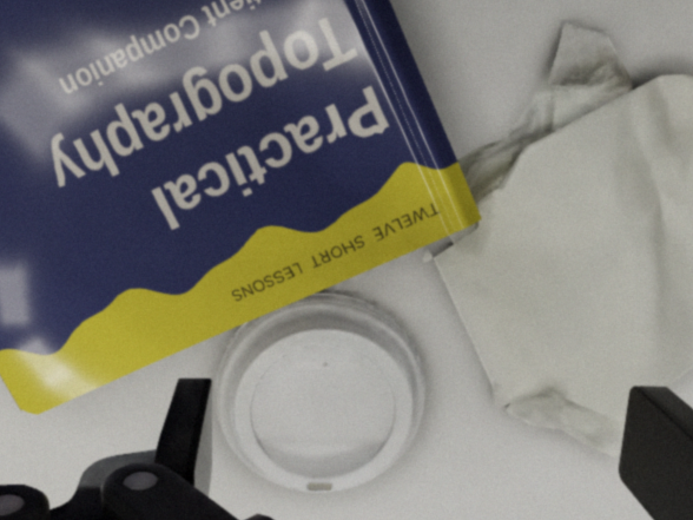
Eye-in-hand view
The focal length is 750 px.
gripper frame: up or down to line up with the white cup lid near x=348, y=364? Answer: down
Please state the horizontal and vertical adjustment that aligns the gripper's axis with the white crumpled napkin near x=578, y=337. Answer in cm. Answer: 9.5 cm right / 3.7 cm down
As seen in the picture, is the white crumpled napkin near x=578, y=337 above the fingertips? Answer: yes
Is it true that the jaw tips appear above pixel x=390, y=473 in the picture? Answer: yes
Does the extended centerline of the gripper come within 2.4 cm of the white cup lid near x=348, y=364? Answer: no
